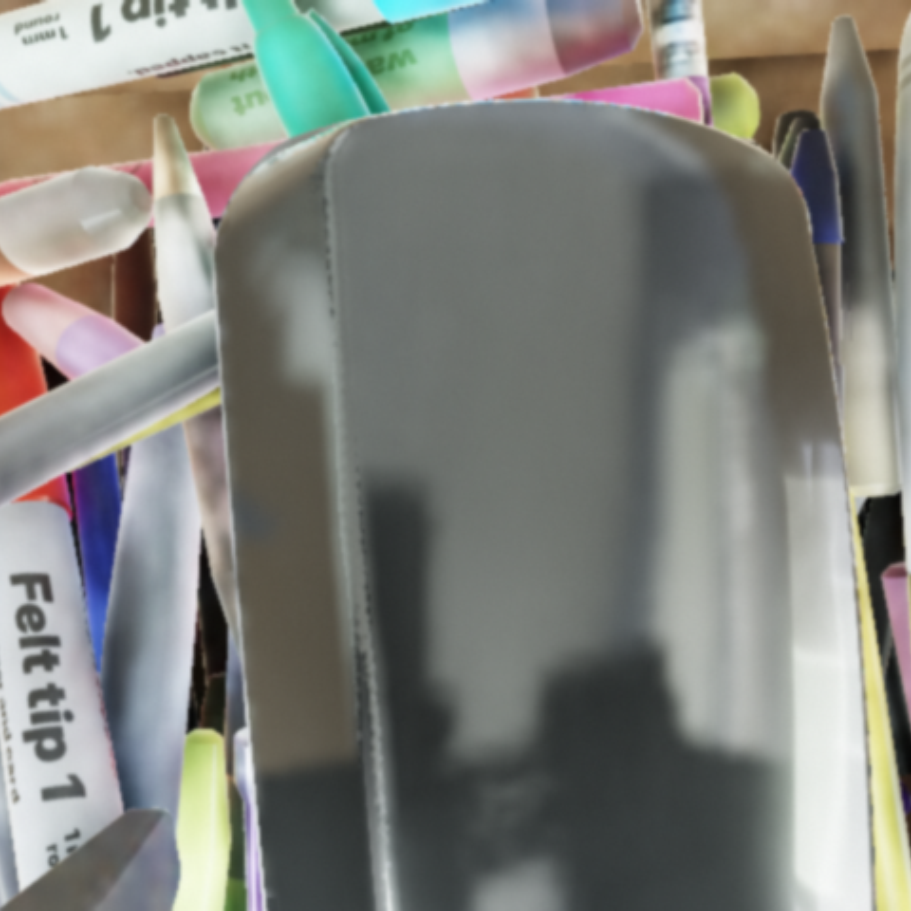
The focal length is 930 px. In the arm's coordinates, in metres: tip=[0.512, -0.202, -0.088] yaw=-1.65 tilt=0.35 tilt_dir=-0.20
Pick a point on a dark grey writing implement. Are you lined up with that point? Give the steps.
Dark grey writing implement: at (166, 376)
Going straight down, the gripper lands at: (548, 804)
Offset right in the image ~ -0.044 m
Offset up in the image ~ 0.052 m
Image right, in the arm's axes = (cos(yaw), sin(yaw)) = (cos(-1.65), sin(-1.65)) = (-0.079, -0.997)
Image up, in the arm's axes = (-sin(yaw), cos(yaw)) = (0.997, -0.079)
Move = offset right * image right + offset up * image up = -0.044 * (-0.079, -0.997) + 0.052 * (0.997, -0.079) = (0.055, 0.040) m
Target = tip + move = (0.512, -0.202) + (0.055, 0.040) = (0.567, -0.162) m
Length of the move = sqrt(0.055**2 + 0.040**2) = 0.068 m
Lined up (within 0.02 m)? 0.068 >= 0.02, so no
